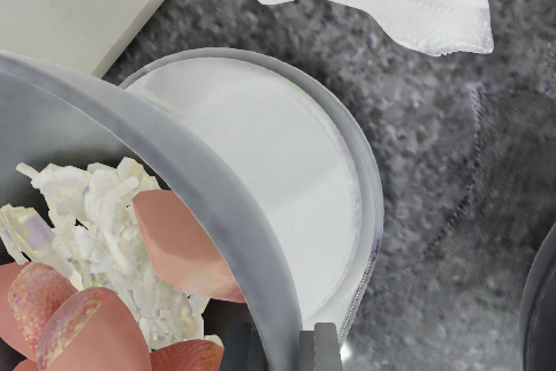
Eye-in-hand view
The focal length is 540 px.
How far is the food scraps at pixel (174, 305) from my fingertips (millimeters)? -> Roughly 65 mm.
